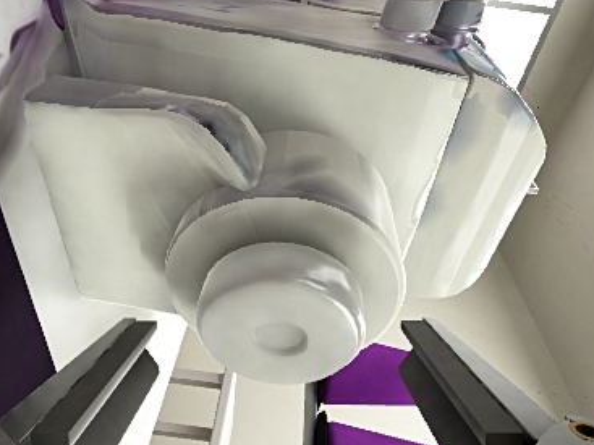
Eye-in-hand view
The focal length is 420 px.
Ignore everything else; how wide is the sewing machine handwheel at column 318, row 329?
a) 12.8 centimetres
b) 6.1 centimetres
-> b) 6.1 centimetres
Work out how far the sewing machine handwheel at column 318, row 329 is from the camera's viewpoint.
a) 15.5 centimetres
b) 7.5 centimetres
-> a) 15.5 centimetres
